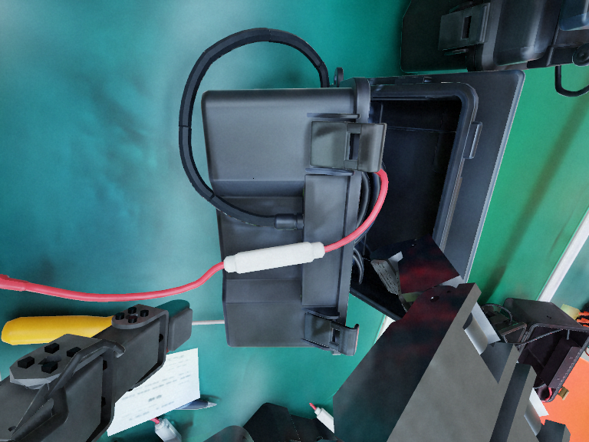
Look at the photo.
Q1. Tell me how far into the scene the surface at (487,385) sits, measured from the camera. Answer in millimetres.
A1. 70

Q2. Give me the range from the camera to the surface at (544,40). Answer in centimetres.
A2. 16.7

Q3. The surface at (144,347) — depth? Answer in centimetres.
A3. 13.2

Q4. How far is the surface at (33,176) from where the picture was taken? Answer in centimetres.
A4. 18.1

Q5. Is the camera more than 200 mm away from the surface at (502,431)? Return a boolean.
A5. False

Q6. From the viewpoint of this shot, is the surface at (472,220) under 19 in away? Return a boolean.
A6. True

